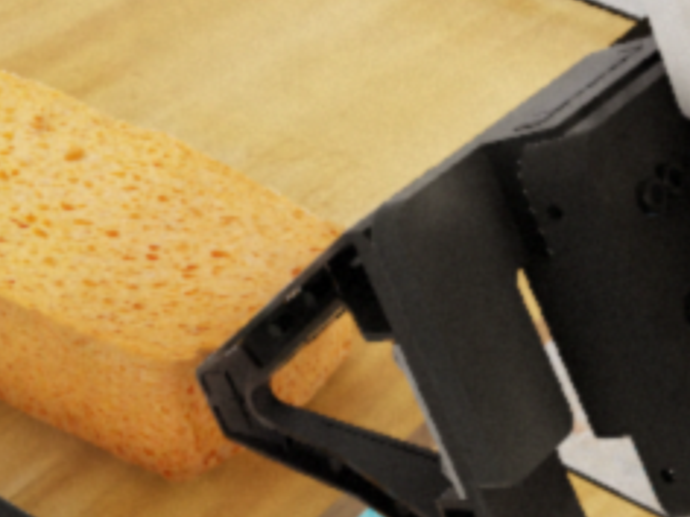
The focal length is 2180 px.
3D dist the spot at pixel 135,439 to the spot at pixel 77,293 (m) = 0.03
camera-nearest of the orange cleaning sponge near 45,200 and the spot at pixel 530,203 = spot at pixel 530,203
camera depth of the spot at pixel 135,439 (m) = 0.45
